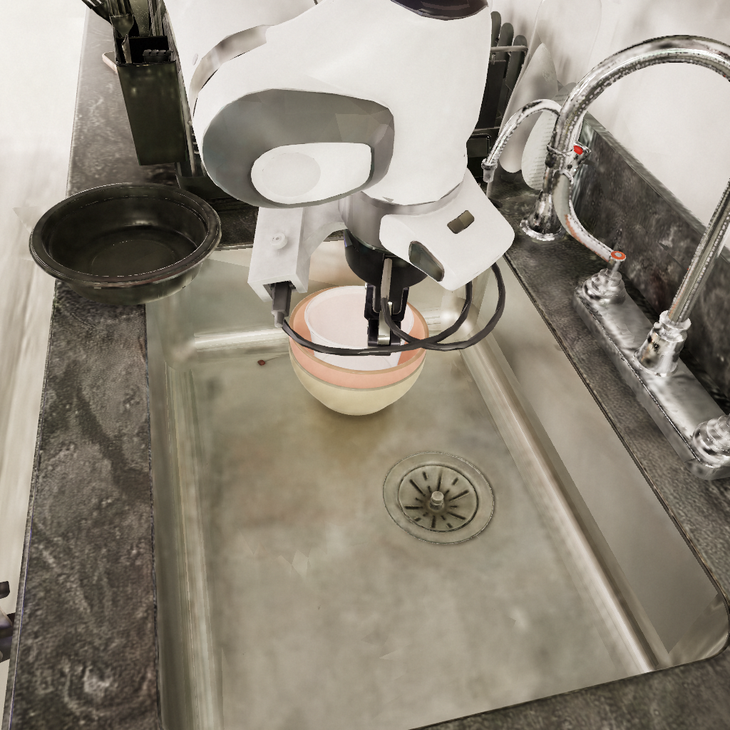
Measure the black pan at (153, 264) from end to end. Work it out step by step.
Actual span ≈ 17.8 cm
Edge pixels: (28, 243), (217, 243)
Span in pixels = 217 - 28 = 189 px
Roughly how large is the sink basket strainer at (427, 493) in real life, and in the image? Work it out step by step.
Actual span ≈ 8.3 cm
Edge pixels: (401, 480), (473, 516)
Span in pixels = √((473 - 401)² + (516 - 480)²) = 80 px
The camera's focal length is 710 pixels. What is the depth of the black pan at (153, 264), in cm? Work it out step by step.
Distance from the camera = focal length × actual span / span in pixels = 710 × 17.8 / 189 = 66.9 cm
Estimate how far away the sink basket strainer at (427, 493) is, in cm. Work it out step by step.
Distance from the camera = focal length × actual span / span in pixels = 710 × 8.3 / 80 = 73.7 cm
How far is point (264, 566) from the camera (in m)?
0.661
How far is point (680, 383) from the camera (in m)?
0.636
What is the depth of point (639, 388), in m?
0.639
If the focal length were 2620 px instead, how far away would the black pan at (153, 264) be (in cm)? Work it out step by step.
Distance from the camera = focal length × actual span / span in pixels = 2620 × 17.8 / 189 = 246.8 cm
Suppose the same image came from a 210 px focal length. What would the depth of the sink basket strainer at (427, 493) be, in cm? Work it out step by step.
Distance from the camera = focal length × actual span / span in pixels = 210 × 8.3 / 80 = 21.8 cm
